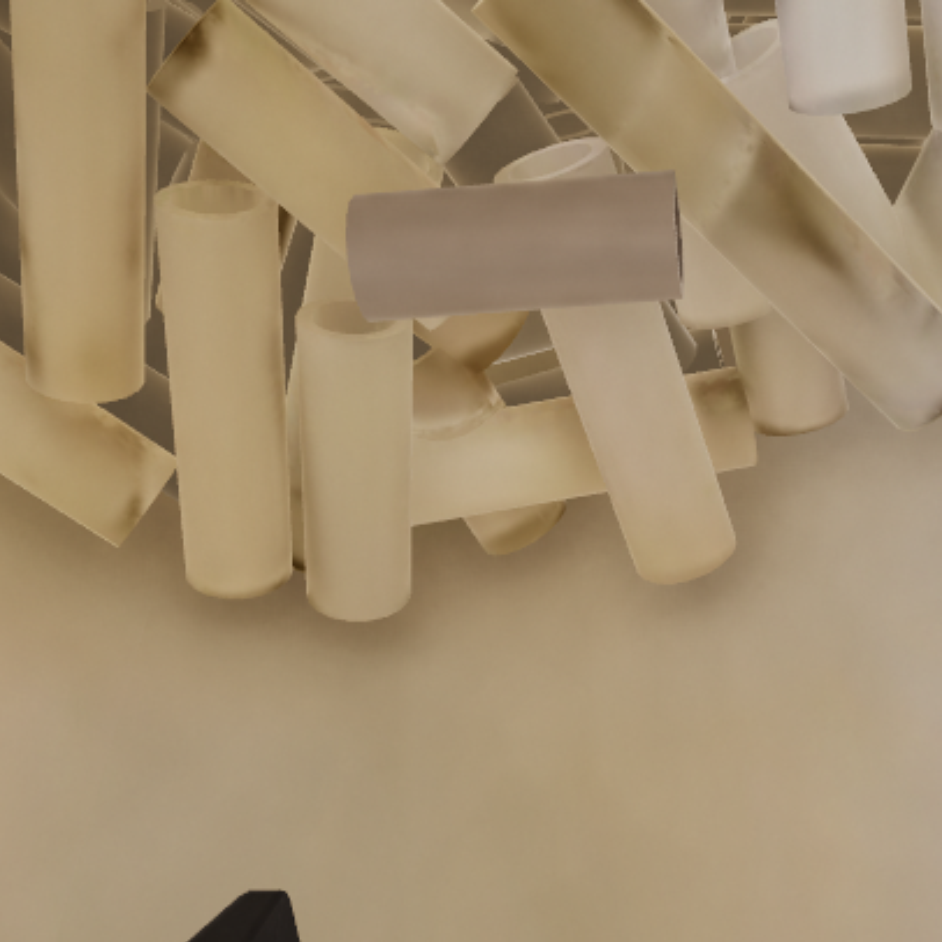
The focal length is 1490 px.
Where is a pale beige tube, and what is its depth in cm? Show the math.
Location: (219, 321)
Endpoints: (214, 181), (233, 598)
Size in pixels = √((233 − 214)² + (598 − 181)²) = 417 px
True size ≈ 6.5 cm
Distance = focal length × true size ÷ size in pixels = 1490 × 6.5 ÷ 417 = 23.2 cm
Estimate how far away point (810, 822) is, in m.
0.203
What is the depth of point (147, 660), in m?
0.235
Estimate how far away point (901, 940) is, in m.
0.184
